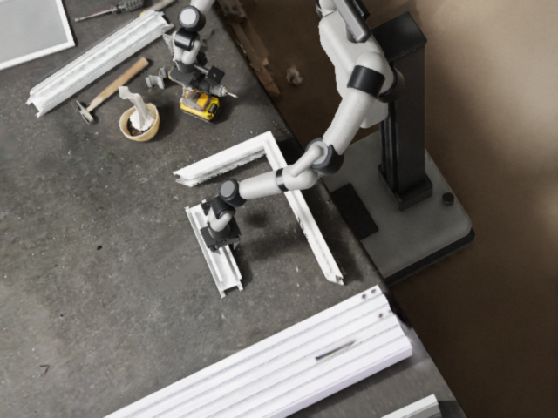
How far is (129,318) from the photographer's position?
4.446 metres

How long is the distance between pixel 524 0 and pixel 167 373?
220.6 cm

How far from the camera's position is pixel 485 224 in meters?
5.439

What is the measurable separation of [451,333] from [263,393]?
47.87 inches

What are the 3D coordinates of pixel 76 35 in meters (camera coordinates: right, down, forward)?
(-0.616, -0.529, 4.823)

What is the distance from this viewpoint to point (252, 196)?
421.3cm

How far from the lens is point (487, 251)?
212.57 inches

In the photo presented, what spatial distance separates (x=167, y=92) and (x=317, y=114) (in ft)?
3.440

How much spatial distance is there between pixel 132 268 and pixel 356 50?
2.967 feet

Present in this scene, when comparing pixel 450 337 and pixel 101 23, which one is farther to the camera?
pixel 450 337

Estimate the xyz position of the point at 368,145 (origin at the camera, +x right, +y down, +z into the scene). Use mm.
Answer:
(303, -214, 5379)

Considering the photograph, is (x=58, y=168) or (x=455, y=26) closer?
(x=58, y=168)

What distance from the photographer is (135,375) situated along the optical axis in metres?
4.378

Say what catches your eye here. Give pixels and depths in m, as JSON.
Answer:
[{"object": "long white profile", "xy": [61, 84], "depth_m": 4.740}, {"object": "white frame profile", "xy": [215, 161], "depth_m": 4.535}]

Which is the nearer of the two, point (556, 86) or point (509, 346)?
point (509, 346)

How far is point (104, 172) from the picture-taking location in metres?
4.631

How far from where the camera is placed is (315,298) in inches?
174.20

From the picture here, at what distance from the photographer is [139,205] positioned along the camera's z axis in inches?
180.37
